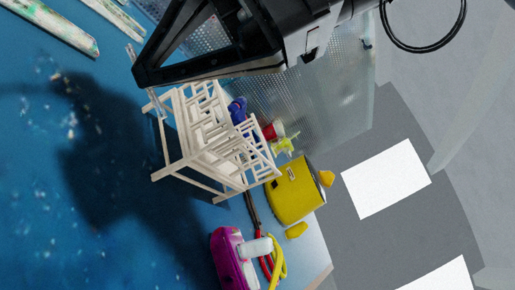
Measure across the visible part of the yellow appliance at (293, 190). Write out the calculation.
Real size ≈ 14.0 cm
Endpoints: (281, 166), (306, 215)
Apparent size = √((306 − 281)² + (215 − 166)²) = 55 px
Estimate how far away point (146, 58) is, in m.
0.15
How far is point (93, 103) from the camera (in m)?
0.26
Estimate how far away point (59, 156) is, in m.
0.19
